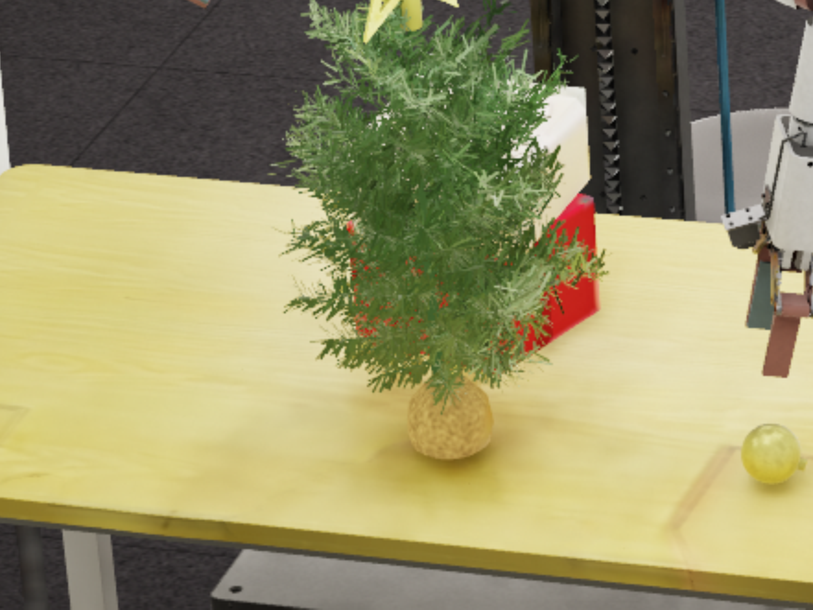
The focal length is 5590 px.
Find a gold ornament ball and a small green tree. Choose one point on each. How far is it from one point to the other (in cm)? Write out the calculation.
Gold ornament ball: pixel (769, 446), depth ~ 450.4 cm
Small green tree: pixel (388, 220), depth ~ 444.8 cm
Difference across the image ~ 35.5 cm
Depth difference = 450.4 - 444.8 = 5.6 cm
Total distance = sqrt(difference across the image**2 + depth difference**2) = sqrt(35.5**2 + 5.6**2) = 35.9 cm
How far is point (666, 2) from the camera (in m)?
5.158
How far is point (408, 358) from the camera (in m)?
4.577
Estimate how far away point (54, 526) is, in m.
4.651
